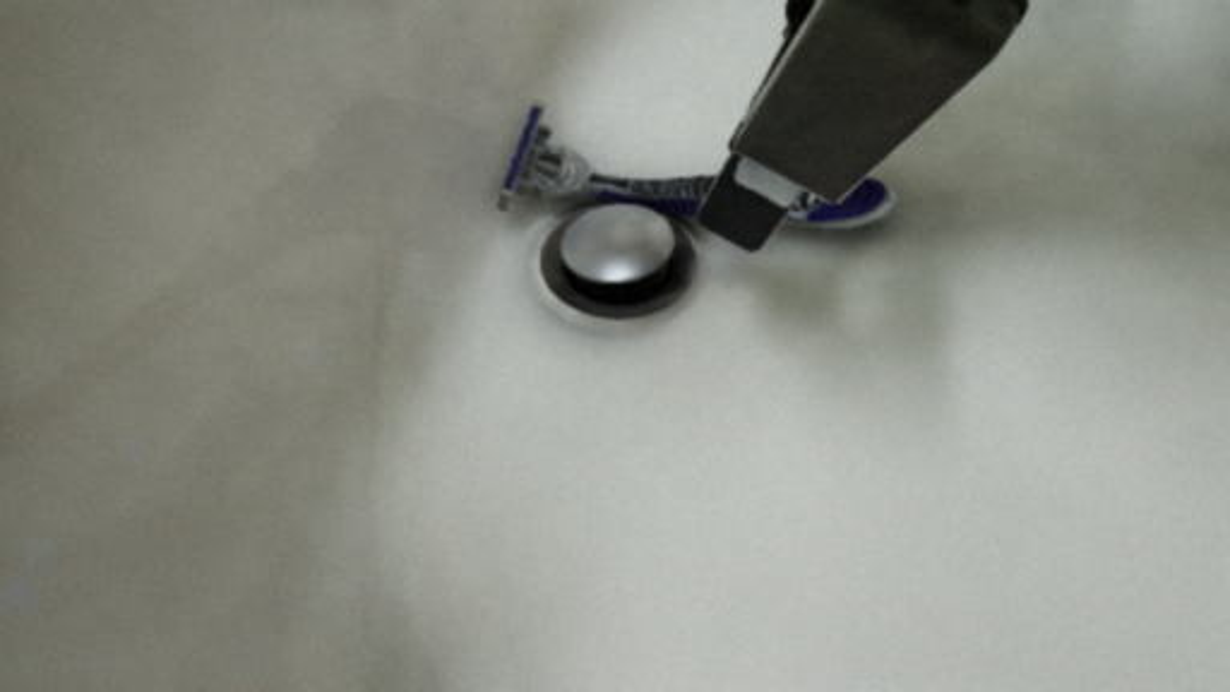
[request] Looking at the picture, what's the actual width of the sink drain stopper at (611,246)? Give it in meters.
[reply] 0.035 metres
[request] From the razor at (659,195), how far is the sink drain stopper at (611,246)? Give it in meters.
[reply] 0.029 metres
